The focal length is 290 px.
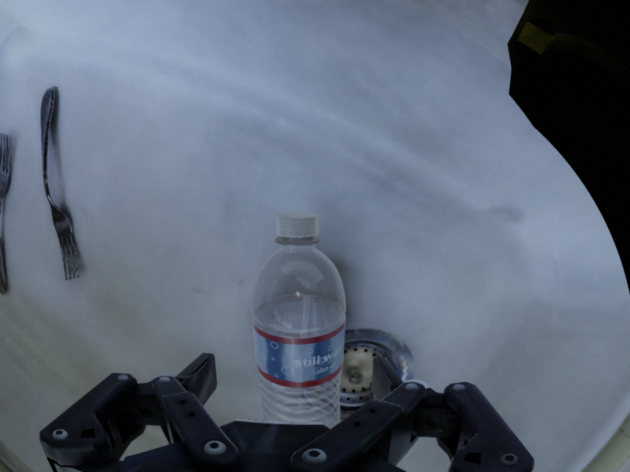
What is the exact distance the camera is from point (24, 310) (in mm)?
239

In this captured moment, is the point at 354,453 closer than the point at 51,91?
Yes

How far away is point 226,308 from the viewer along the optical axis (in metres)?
0.237

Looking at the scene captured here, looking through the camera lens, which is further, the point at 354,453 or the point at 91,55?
the point at 91,55

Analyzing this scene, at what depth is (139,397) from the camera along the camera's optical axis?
92 mm

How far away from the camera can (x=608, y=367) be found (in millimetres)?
119

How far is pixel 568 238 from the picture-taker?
0.152 m

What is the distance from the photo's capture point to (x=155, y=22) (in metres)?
0.125

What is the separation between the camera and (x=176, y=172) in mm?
215

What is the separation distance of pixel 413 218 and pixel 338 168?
0.070 m

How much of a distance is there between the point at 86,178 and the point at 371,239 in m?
0.265

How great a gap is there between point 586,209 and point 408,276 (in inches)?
5.86

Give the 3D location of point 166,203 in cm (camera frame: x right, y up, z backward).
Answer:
(-12.2, 2.7, -22.0)

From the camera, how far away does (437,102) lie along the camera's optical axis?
0.115 m

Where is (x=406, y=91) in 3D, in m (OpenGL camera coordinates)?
(0.042, 0.066, -0.119)

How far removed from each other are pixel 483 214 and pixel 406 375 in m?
0.167

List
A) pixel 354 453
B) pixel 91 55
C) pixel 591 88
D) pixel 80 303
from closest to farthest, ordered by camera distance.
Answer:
pixel 591 88
pixel 354 453
pixel 91 55
pixel 80 303
